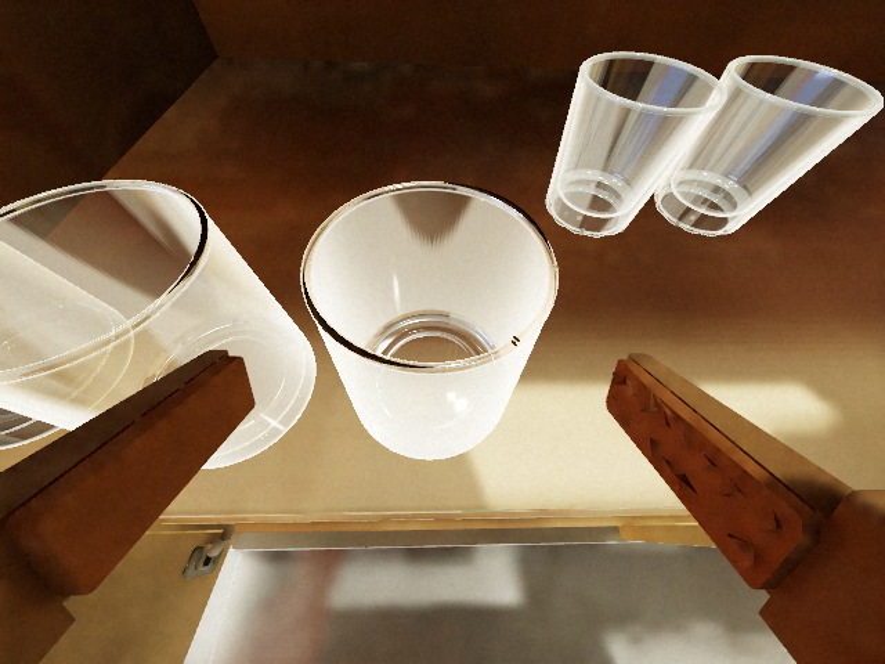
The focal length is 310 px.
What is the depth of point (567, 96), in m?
0.352
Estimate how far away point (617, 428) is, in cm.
15.4
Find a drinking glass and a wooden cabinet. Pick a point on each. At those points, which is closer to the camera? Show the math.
Drinking glass: pixel (426, 298), depth ≈ 16.0 cm
Wooden cabinet: pixel (638, 530), depth ≈ 39.4 cm
Compare the depths: 16.0 < 39.4
Closer: drinking glass
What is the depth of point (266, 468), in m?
0.139
